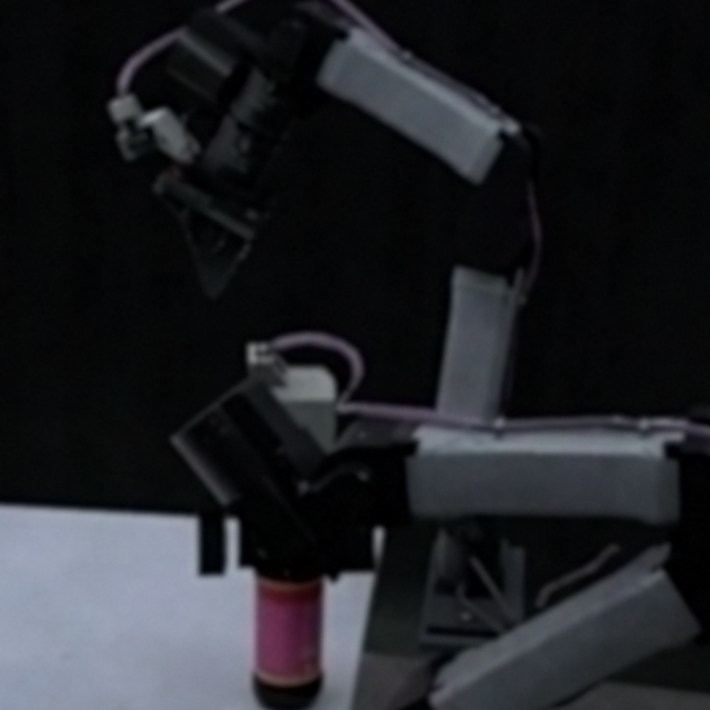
- camera-to-soy sauce bottle at (300, 634) distance: 4 feet.
- closer to camera (the point at (415, 678) vs the point at (117, 568)): The point at (415, 678).
- the point at (368, 529) camera range: 4 feet.
- the point at (334, 461) depth (from camera): 3 feet.
